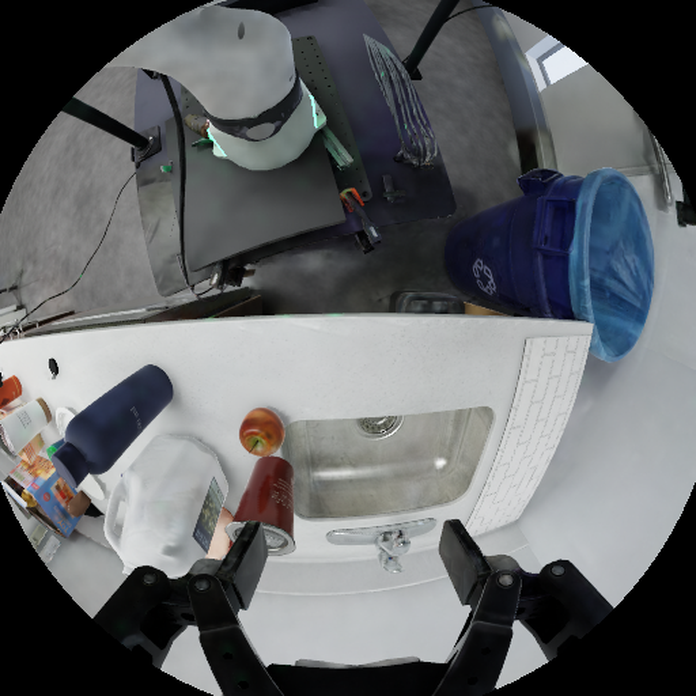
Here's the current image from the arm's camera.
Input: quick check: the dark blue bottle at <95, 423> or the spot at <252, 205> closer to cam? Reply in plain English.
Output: Going with the dark blue bottle at <95, 423>.
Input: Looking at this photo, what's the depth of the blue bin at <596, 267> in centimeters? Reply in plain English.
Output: The depth is 63.3 centimeters.
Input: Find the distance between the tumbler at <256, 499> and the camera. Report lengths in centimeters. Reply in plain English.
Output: Estimated at 28.1 centimeters.
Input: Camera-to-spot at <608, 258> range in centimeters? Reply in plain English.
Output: Approximately 56.8 centimeters.
